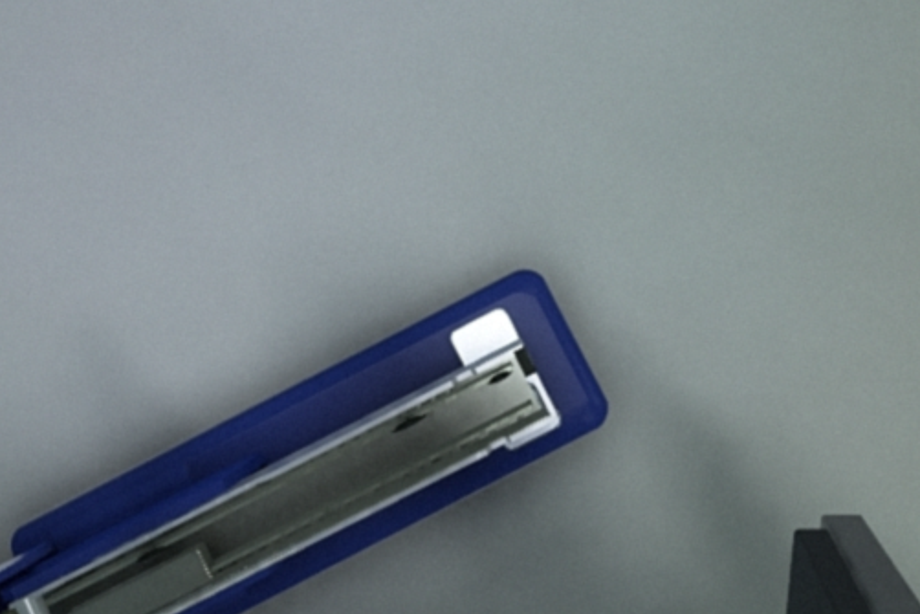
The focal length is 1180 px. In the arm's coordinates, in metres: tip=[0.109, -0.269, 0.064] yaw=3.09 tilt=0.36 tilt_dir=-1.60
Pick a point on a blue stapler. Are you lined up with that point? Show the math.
Blue stapler: pixel (508, 349)
Where the gripper would land: (374, 424)
Error right in the picture ~ 0.026 m
Error up in the picture ~ 0.015 m
Picture right, in the arm's axes = (cos(yaw), sin(yaw)) = (cos(3.09), sin(3.09)) = (-0.999, 0.052)
Picture up, in the arm's axes = (-sin(yaw), cos(yaw)) = (-0.052, -0.999)
Move = error right * picture right + error up * picture up = 0.026 * (-0.999, 0.052) + 0.015 * (-0.052, -0.999) = (-0.027, -0.014) m
New position = tip + move = (0.109, -0.269) + (-0.027, -0.014) = (0.082, -0.283) m
Distance to move = sqrt((-0.027)**2 + (-0.014)**2) = 0.030 m
Lined up (within 0.02 m)? 0.030 >= 0.02, so no
